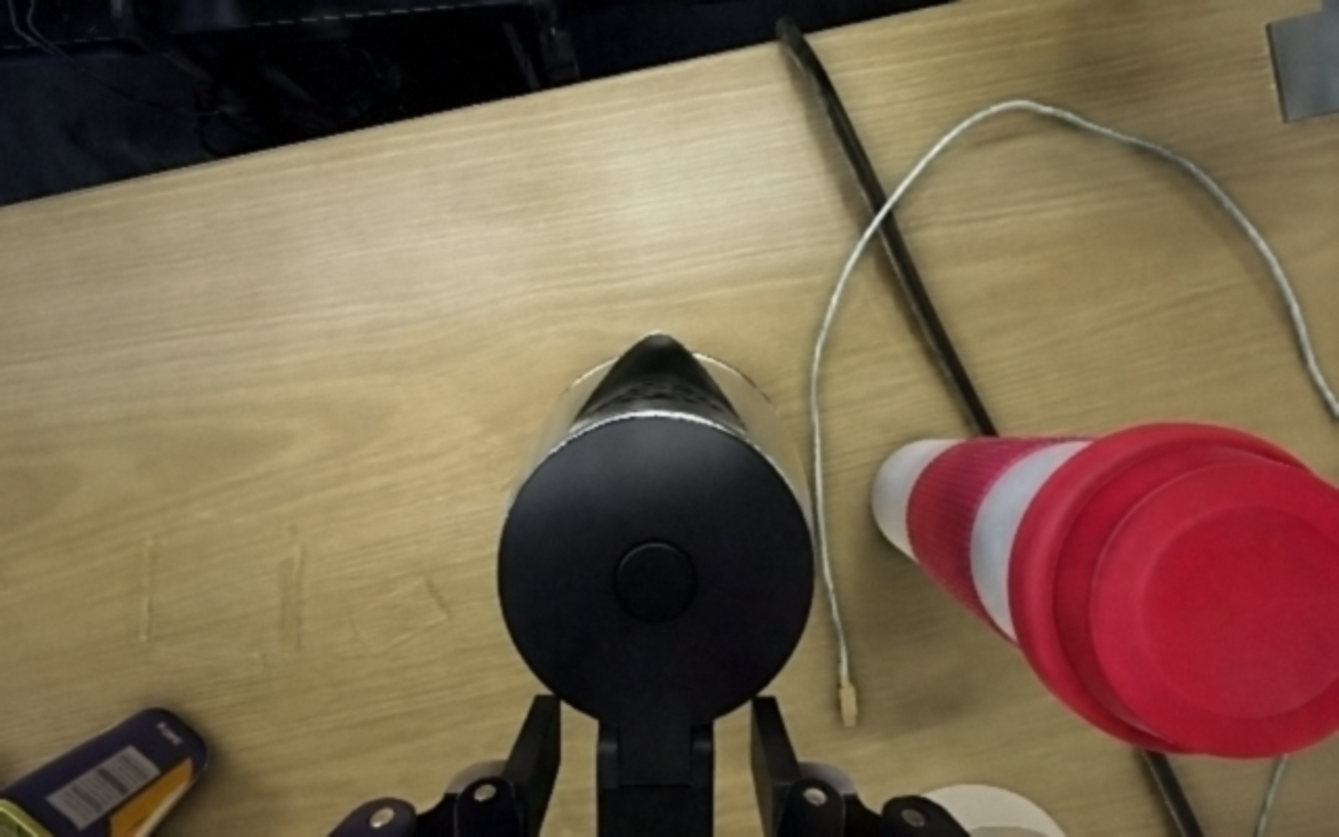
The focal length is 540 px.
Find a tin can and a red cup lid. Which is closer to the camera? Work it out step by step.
Tin can: pixel (130, 802), depth ≈ 27.4 cm
Red cup lid: pixel (1231, 635), depth ≈ 14.5 cm
Depths: 14.5 < 27.4
Answer: red cup lid
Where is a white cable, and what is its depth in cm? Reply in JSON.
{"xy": [848, 695], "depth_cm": 31.4}
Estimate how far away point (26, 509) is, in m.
0.319
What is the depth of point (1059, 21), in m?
0.312
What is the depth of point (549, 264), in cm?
31.5
